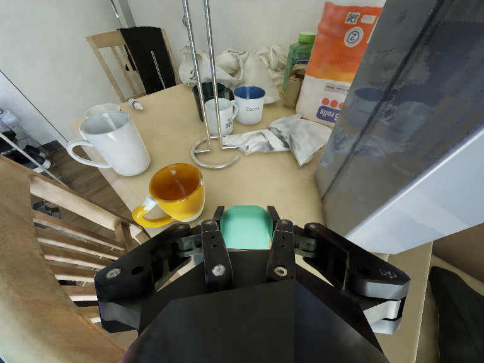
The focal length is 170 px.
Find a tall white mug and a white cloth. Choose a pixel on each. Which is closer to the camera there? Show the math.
Tall white mug: at (104, 128), depth ≈ 37.4 cm
White cloth: at (242, 140), depth ≈ 47.0 cm
Comparison: 37.4 < 47.0
Answer: tall white mug
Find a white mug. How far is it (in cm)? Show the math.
Location: (247, 106)
Edges: (243, 124), (250, 85)
Size in the image = sqrt((250 - 243)^2 + (124 - 85)^2) = 40 px
True size ≈ 12.6 cm
Distance from the camera = focal length * true size / size in the image = 170 * 12.6 / 40 = 53.5 cm
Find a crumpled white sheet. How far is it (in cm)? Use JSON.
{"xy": [309, 138], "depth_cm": 42.6}
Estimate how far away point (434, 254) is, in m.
0.619
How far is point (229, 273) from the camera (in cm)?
6.9
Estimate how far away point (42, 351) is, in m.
0.142
